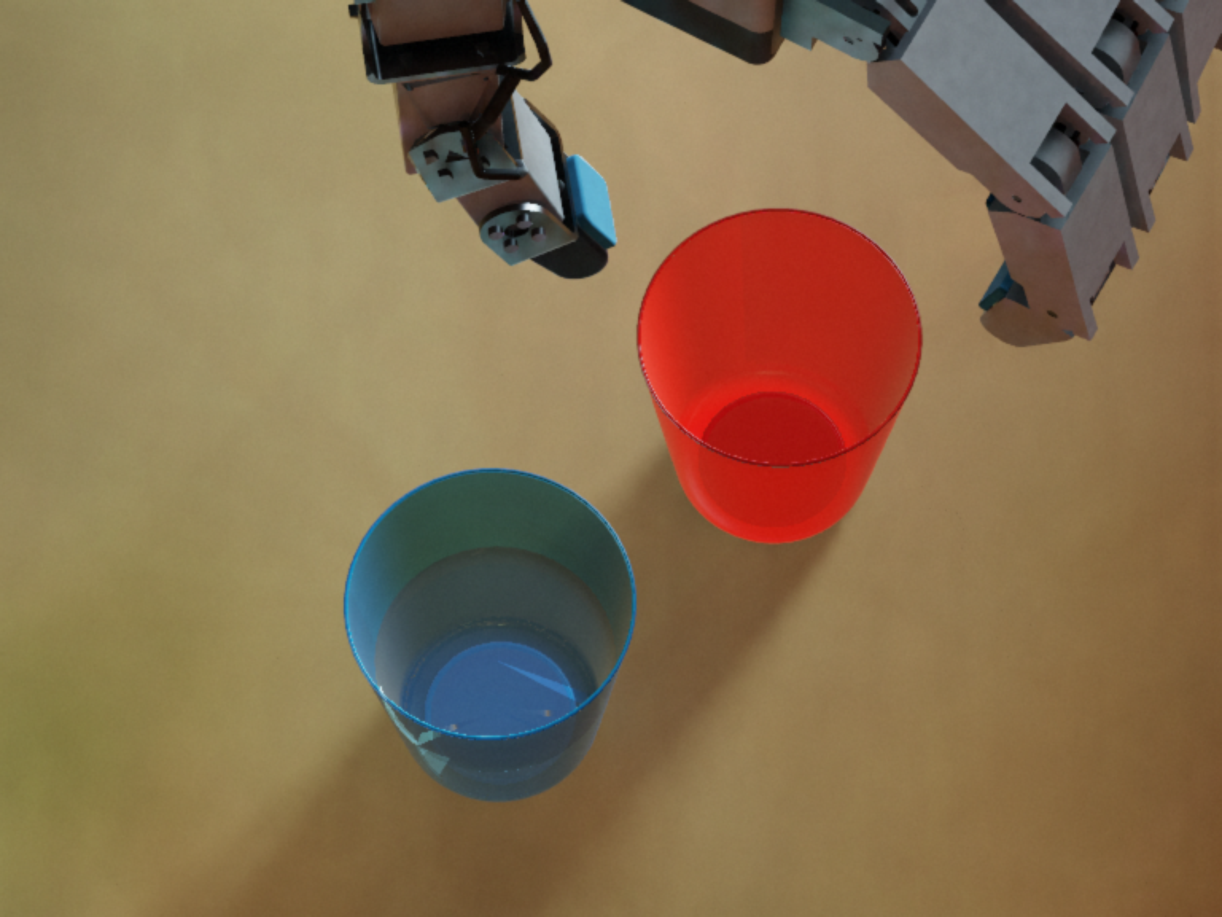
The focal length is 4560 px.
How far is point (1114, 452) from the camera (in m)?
1.319
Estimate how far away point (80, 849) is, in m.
1.273
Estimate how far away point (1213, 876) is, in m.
1.267
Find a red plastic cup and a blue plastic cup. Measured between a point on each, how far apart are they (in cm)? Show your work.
Red plastic cup: at (793, 325), depth ~ 130.6 cm
Blue plastic cup: at (511, 691), depth ~ 124.5 cm
Difference across the image ~ 12.9 cm
Depth difference = 130.6 - 124.5 = 6.1 cm
Distance = sqrt(difference across the image**2 + depth difference**2) = sqrt(12.9**2 + 6.1**2) = 14.3 cm
